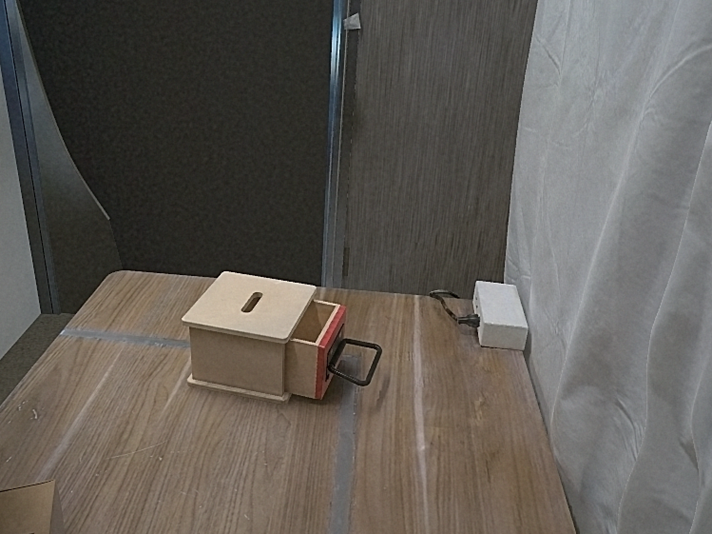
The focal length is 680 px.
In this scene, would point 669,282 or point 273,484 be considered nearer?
point 669,282

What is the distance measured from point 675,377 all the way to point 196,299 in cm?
82.4

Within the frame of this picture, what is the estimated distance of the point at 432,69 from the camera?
7.229 ft

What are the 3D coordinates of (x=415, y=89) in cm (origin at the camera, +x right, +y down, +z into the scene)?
(19.8, -59.0, 223.4)

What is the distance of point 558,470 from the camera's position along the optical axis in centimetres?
86.9

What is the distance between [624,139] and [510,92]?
1555 millimetres

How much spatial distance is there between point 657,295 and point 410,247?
6.053 feet

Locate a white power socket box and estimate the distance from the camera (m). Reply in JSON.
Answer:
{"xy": [497, 304], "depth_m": 1.125}

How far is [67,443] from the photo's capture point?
84.4 centimetres

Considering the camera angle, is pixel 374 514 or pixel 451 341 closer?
pixel 374 514

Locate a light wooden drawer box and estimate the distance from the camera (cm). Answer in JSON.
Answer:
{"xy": [240, 333], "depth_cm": 89.2}

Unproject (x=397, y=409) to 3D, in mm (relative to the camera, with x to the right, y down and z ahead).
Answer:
(58, 198, 940)

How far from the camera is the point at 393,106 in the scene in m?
2.263

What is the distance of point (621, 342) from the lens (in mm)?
716

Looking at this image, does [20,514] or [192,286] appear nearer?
[20,514]

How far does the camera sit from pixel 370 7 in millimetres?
2122

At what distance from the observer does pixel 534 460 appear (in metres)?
0.868

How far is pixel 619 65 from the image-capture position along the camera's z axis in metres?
0.769

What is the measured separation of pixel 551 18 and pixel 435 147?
4.174 feet
